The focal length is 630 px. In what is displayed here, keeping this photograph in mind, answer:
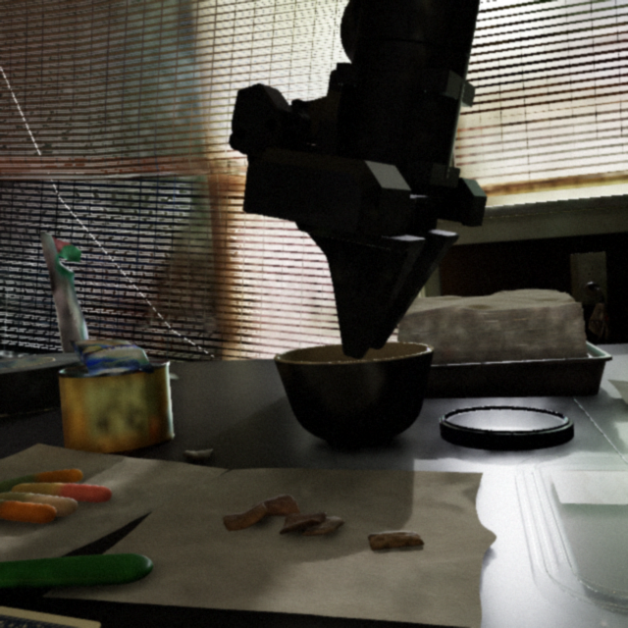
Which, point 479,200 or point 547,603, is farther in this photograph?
point 479,200

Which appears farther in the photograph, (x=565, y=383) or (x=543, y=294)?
(x=543, y=294)

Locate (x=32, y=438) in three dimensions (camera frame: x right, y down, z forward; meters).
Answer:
(-0.241, 0.106, 0.541)

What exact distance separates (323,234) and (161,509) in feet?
0.547

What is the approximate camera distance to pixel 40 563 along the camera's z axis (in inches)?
10.00

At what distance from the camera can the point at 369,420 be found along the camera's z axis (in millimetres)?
408

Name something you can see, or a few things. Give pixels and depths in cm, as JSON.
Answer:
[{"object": "napkin tray", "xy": [513, 381], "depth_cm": 56.3}, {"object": "round lid", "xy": [472, 423], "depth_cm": 44.1}, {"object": "white napkin", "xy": [348, 590], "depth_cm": 23.0}, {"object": "green spoon", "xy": [24, 570], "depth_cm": 24.9}]

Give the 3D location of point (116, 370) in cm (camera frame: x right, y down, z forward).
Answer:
(-13.8, 3.9, 44.3)

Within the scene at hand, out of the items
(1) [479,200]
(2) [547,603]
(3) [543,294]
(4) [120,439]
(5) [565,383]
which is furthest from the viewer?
(3) [543,294]

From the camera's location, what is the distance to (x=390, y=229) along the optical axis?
25.6 cm

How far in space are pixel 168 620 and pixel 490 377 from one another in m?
0.405

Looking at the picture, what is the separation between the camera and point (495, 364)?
0.558 meters

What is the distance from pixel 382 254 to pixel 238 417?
0.307 meters

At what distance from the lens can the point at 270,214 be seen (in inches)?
10.13

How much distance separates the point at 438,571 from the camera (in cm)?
24.0

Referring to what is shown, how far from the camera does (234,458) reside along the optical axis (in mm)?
431

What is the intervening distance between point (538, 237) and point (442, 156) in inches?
46.11

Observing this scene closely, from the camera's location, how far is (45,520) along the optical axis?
32.2 centimetres
